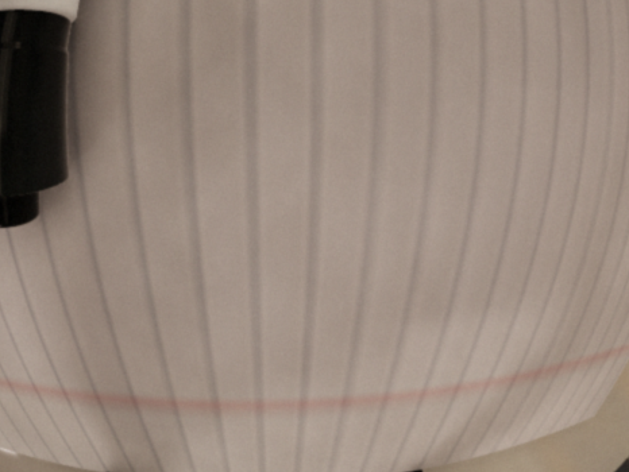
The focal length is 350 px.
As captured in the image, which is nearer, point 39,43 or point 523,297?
point 39,43

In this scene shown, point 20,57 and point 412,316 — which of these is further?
point 412,316

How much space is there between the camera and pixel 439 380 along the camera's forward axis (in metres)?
0.067

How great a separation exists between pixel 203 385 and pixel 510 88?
0.076m

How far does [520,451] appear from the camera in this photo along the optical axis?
0.330 feet

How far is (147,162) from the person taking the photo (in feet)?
0.146

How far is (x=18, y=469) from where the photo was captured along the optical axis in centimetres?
7.5

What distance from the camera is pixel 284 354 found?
5.9 cm

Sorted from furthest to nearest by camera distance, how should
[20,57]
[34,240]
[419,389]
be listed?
[419,389]
[34,240]
[20,57]

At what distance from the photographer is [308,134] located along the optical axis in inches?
1.84

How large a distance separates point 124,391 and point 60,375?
0.016m

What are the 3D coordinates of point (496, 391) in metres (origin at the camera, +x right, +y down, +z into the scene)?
(0.046, 0.037, 0.073)

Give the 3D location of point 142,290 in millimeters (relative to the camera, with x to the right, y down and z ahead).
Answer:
(-28, 9, 51)

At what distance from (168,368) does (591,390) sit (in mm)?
128

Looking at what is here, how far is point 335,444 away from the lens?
0.232 feet

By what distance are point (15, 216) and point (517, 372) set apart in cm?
10.3

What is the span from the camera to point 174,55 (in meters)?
0.040

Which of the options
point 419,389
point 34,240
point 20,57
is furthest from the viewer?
point 419,389

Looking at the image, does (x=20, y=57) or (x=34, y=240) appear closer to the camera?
(x=20, y=57)

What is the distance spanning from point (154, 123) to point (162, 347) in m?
0.038

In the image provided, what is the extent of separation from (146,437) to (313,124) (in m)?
0.074

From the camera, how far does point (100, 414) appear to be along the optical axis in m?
0.060

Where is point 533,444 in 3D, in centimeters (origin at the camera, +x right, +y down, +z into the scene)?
(8.9, 7.8, 10.1)
